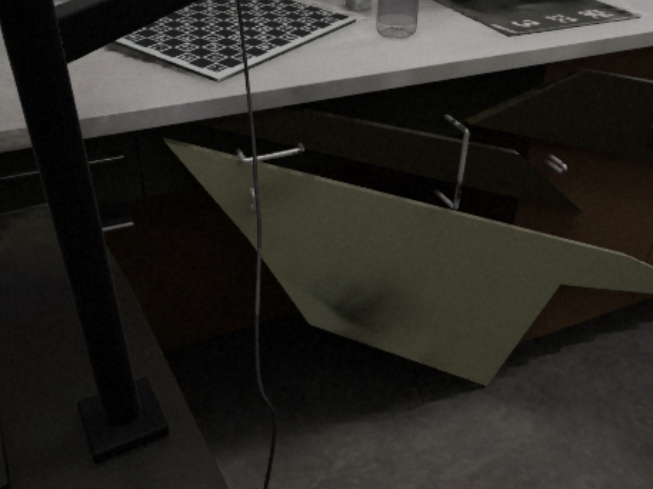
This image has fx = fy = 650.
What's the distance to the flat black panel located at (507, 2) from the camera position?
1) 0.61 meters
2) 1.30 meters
2)
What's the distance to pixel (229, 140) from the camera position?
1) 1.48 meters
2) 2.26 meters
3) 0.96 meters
3)
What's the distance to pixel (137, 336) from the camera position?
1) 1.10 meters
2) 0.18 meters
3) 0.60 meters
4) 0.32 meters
3)
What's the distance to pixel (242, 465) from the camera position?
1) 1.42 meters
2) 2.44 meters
1)
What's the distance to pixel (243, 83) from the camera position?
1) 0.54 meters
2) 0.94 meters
2)
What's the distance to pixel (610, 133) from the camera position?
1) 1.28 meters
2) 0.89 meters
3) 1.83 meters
1)
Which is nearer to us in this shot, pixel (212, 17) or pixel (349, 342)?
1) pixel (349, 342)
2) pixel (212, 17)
2)
